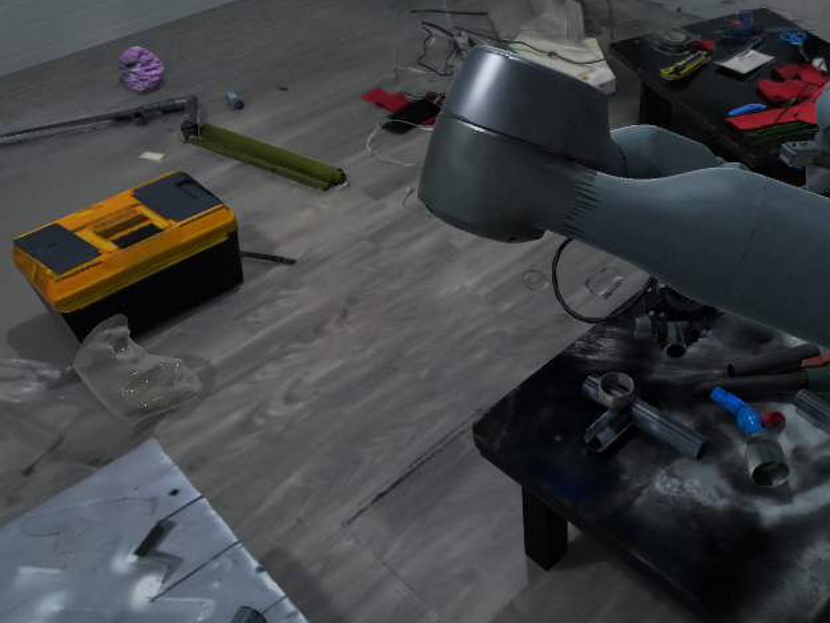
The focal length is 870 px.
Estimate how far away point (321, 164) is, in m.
2.10
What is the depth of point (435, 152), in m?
0.54
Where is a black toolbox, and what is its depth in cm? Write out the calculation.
Position in the image: (152, 262)
Edge pixels: (107, 198), (162, 326)
Apparent size = √((162 − 107)² + (326 − 198)²) = 139 px
True size ≈ 27.3 cm
Distance = focal length × true size ÷ apparent size = 870 × 27.3 ÷ 139 = 170.9 cm
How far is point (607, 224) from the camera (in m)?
0.52
